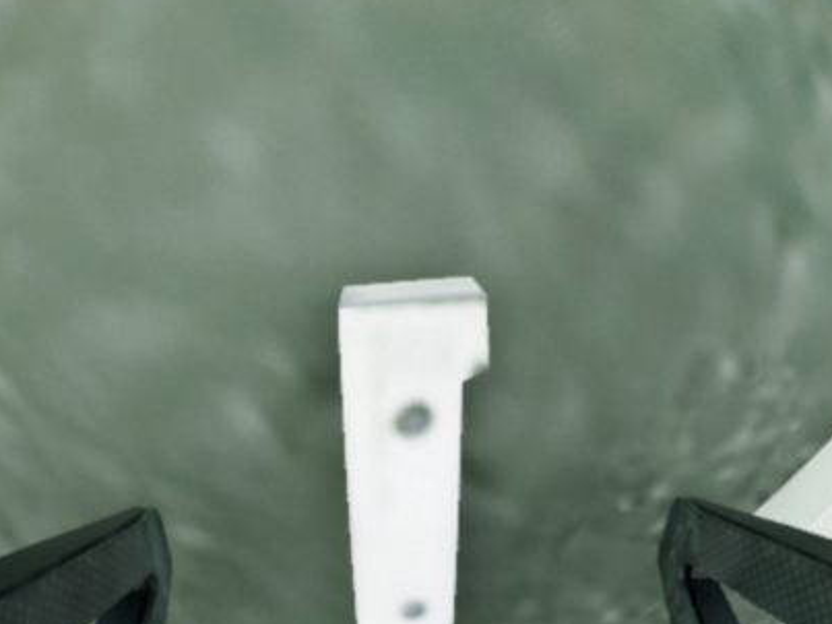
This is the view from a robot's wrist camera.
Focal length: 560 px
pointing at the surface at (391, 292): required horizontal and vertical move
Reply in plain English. 0.5 centimeters to the left and 4.2 centimeters up in the gripper's frame.
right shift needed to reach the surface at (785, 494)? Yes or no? Yes.
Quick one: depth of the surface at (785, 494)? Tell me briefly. That's 9.9 centimeters.
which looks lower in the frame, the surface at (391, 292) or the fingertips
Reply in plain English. The fingertips are lower in the frame.
